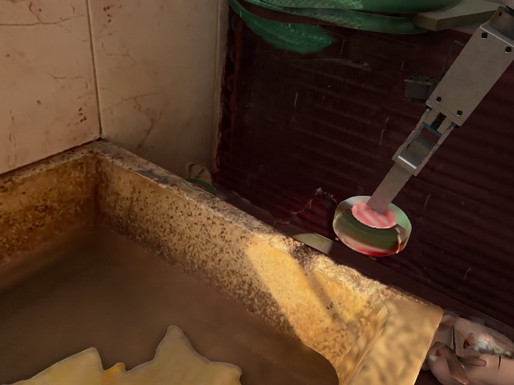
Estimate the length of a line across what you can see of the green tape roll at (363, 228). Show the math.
Real size ≈ 8.7 cm
Edge pixels: (334, 215), (408, 237)
Size in the image = √((408 - 334)² + (237 - 215)²) = 77 px
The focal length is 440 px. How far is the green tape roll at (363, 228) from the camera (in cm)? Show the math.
Depth = focal length · real size / size in the image = 440 · 8.7 / 77 = 49.7 cm
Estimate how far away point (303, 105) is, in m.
0.722
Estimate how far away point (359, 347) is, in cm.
46.1
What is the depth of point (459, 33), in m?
0.554
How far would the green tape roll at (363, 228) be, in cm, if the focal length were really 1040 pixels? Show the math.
Depth = focal length · real size / size in the image = 1040 · 8.7 / 77 = 117.5 cm
